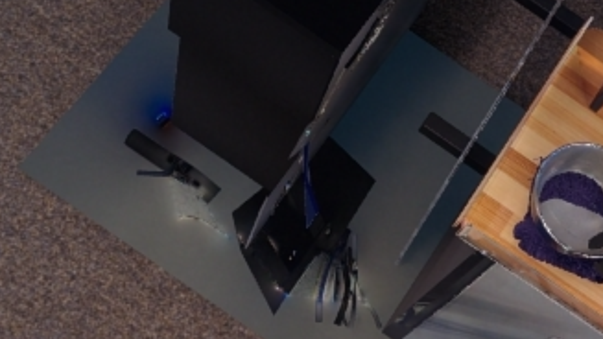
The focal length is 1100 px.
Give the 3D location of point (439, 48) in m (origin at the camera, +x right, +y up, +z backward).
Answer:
(0.219, 0.192, -1.724)

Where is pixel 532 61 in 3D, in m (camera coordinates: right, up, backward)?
(0.372, 0.174, -1.742)

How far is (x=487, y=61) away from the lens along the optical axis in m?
1.730

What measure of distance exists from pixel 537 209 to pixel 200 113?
61.5cm

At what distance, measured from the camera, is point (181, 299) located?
153.6cm

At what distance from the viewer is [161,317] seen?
1524 millimetres

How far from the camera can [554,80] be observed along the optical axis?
3.732 ft

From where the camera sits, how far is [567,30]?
175.1cm

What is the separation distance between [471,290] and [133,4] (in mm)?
734

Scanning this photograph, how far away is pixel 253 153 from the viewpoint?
4.979 ft

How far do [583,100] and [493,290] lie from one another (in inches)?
9.01

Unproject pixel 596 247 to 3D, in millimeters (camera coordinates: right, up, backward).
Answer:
(280, -75, -1023)

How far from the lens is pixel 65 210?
1.554 meters

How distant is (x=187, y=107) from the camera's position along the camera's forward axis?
1.525 m

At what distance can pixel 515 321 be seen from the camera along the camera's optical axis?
3.957 ft
